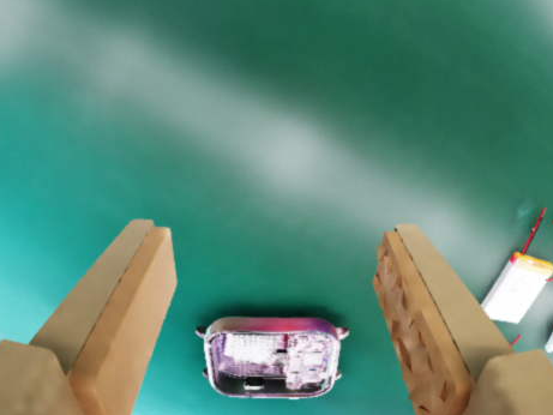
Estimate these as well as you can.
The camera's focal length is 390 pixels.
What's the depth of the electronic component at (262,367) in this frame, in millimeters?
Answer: 135 millimeters.
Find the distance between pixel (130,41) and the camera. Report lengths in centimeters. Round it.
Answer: 9 centimeters.
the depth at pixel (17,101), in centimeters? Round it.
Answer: 10 centimeters.
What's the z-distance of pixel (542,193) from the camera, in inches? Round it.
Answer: 4 inches.
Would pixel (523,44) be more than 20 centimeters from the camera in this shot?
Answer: No.
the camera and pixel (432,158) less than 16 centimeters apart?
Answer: Yes.
